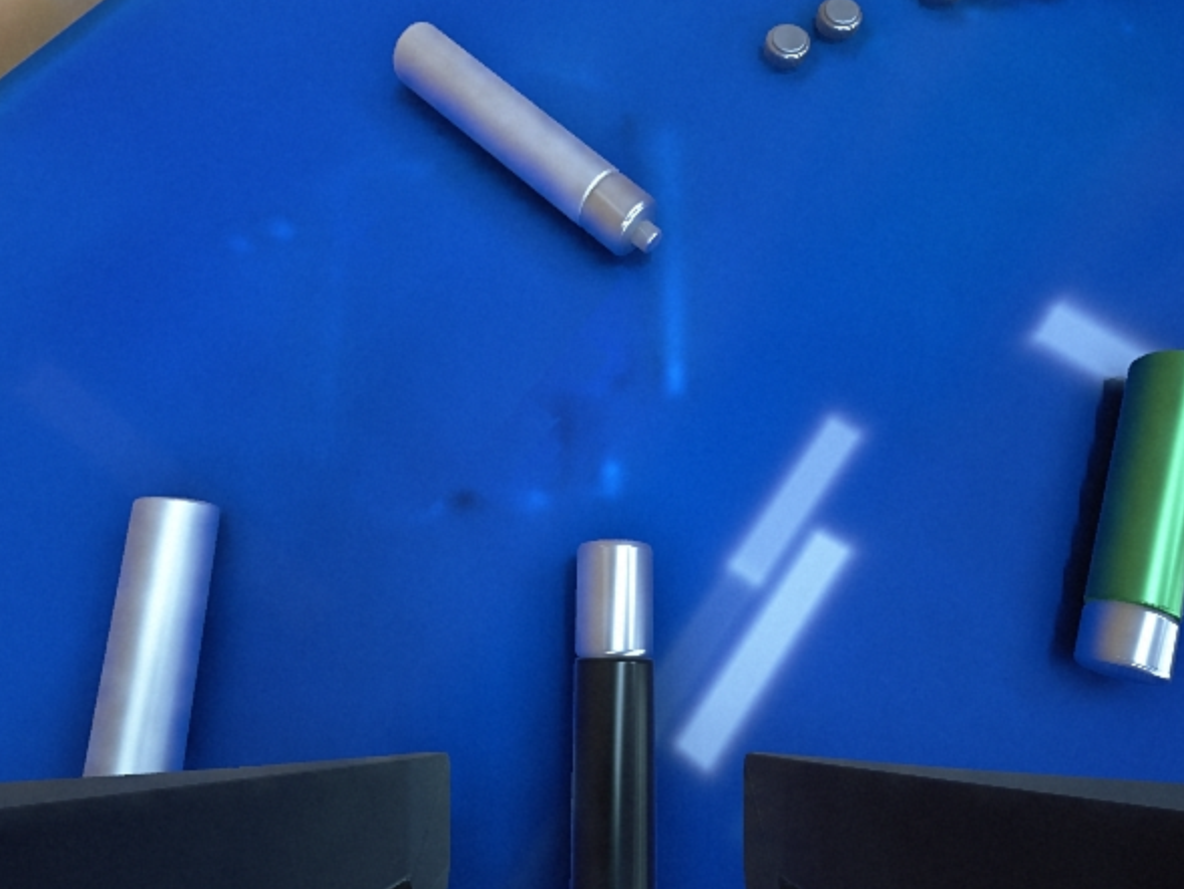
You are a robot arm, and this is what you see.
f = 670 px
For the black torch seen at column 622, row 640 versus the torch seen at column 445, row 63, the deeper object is the torch.
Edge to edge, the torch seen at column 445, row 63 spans 1.2 cm.
